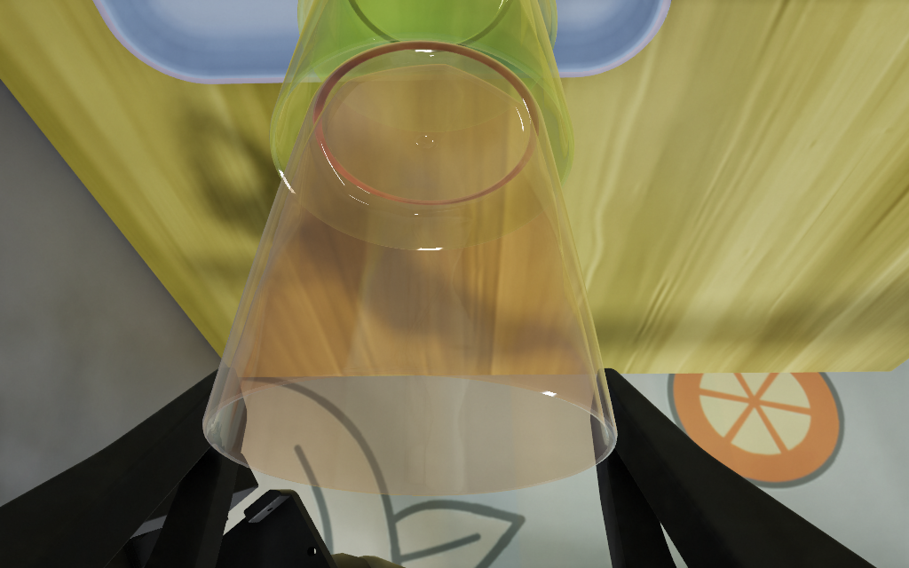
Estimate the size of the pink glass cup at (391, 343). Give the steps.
Physical span ~ 9.4 cm
Opposite edges: (333, 70), (424, 495)
Span in the image = sqrt((424 - 333)**2 + (495 - 70)**2) = 435 px
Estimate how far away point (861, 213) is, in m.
0.373
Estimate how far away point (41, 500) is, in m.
0.077
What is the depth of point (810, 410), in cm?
56.4
